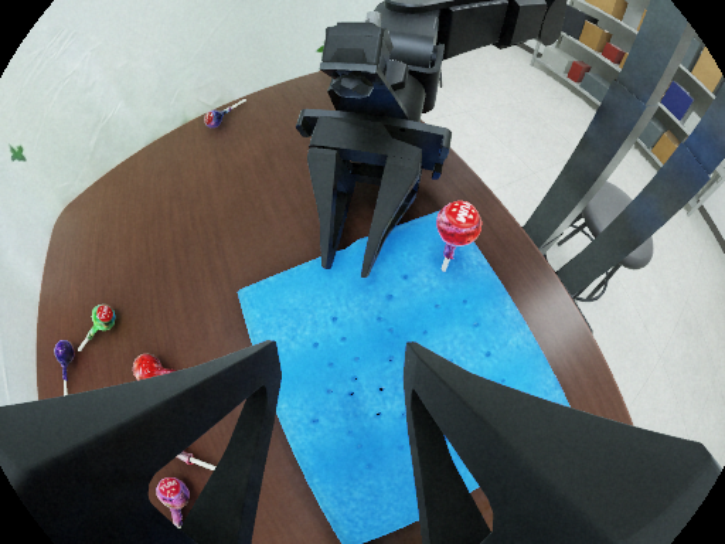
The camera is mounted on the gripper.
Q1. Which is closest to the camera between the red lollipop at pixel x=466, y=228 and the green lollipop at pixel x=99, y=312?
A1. red lollipop

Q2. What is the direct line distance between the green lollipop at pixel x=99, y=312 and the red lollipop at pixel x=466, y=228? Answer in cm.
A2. 30.9

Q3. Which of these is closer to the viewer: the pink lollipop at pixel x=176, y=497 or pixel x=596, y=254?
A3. pink lollipop at pixel x=176, y=497

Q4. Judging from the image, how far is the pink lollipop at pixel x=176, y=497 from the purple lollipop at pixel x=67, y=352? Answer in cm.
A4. 19.8

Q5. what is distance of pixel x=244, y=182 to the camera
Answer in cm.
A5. 26.9

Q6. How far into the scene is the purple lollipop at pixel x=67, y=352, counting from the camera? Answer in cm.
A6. 17.0

